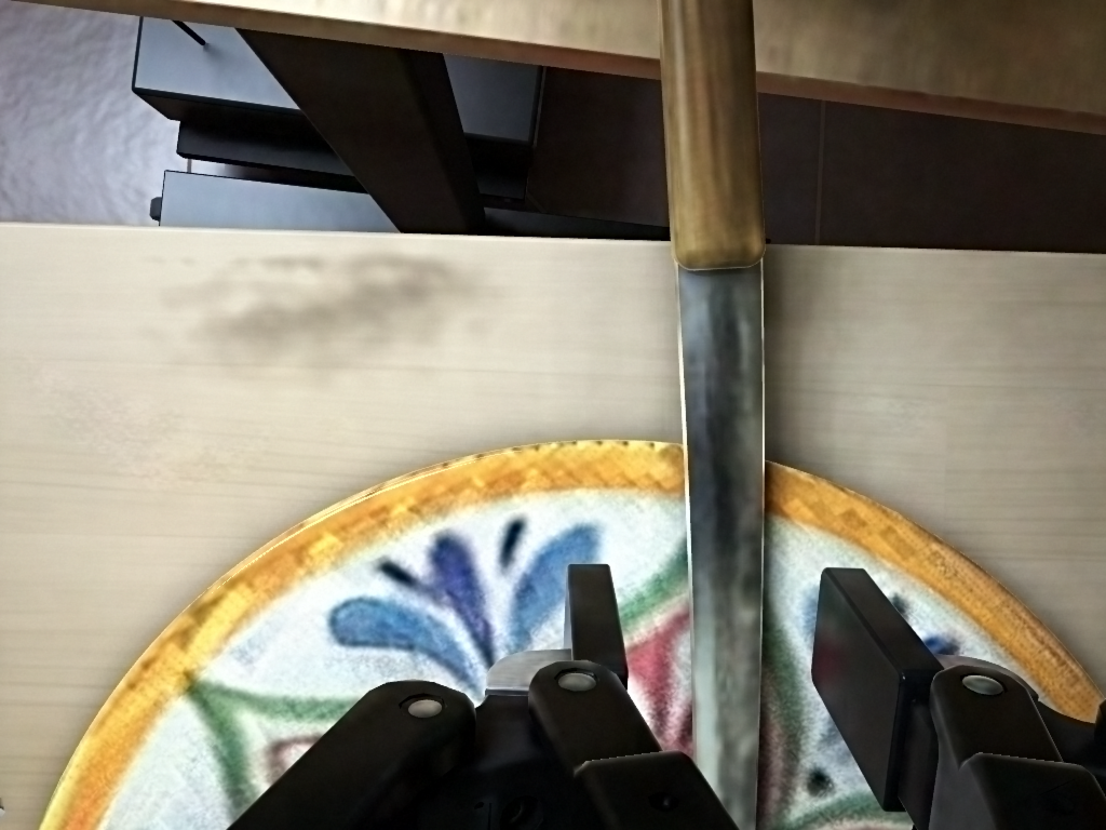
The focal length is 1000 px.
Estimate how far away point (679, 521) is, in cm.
22.1
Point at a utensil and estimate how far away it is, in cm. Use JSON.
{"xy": [724, 86], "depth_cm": 20.5}
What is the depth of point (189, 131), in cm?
106.0
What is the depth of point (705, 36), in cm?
20.4
